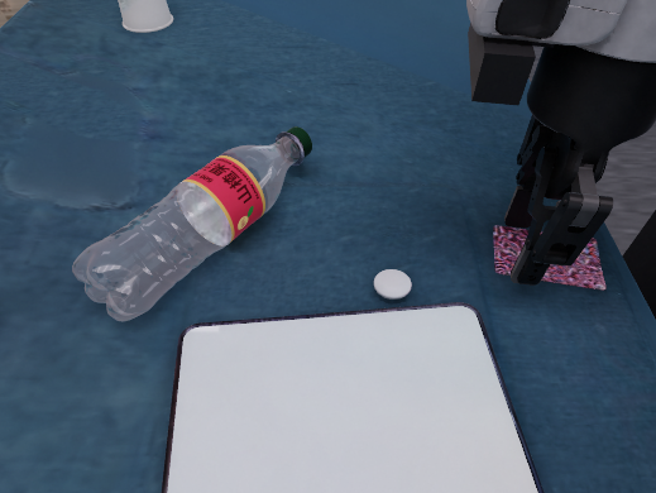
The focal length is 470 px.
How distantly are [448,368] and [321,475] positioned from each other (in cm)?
11.7

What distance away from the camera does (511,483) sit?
0.869 feet

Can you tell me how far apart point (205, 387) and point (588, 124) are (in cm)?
28.6

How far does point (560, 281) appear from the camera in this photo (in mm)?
386

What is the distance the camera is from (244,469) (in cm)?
26.9

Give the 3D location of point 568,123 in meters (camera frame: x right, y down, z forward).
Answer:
(0.138, -0.066, 0.286)

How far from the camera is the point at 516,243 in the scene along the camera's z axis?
1.376ft

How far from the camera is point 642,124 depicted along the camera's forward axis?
28.0 cm

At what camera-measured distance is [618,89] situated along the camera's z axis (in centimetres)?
26.4

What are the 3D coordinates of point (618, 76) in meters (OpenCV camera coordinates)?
(0.150, -0.083, 0.261)

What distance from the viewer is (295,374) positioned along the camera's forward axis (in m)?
0.318

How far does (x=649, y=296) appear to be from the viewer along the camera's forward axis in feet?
1.915
